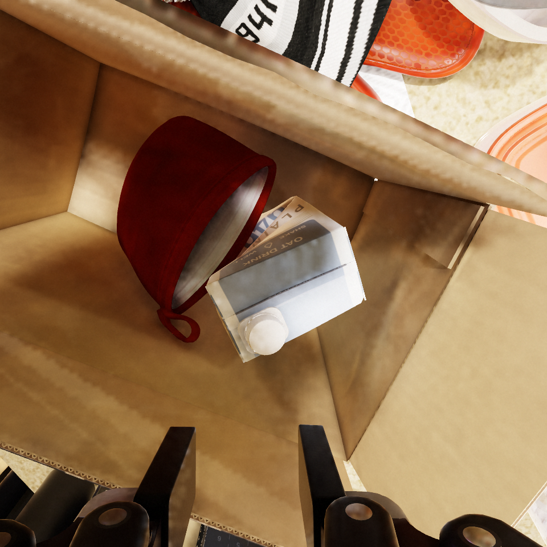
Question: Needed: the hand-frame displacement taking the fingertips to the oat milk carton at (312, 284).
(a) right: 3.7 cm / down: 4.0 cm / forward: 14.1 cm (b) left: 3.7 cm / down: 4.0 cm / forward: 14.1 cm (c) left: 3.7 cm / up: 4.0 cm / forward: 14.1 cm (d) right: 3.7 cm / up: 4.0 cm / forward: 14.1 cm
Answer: (d) right: 3.7 cm / up: 4.0 cm / forward: 14.1 cm

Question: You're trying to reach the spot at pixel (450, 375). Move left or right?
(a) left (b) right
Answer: (b) right

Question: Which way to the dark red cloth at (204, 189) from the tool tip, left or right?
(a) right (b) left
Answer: (b) left

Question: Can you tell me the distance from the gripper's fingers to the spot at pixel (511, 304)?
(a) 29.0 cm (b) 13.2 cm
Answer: (b) 13.2 cm

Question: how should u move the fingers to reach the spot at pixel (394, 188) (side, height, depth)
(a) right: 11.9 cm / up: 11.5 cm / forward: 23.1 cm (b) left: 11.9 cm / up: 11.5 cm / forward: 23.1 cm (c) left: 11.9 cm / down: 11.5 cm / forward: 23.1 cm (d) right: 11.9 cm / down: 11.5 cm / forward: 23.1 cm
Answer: (a) right: 11.9 cm / up: 11.5 cm / forward: 23.1 cm

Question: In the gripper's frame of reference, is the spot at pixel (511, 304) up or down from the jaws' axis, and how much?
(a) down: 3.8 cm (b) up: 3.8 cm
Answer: (b) up: 3.8 cm

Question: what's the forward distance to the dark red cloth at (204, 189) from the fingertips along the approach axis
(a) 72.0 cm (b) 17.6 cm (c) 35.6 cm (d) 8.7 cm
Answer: (b) 17.6 cm

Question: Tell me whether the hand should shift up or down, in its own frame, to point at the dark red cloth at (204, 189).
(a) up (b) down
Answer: (a) up

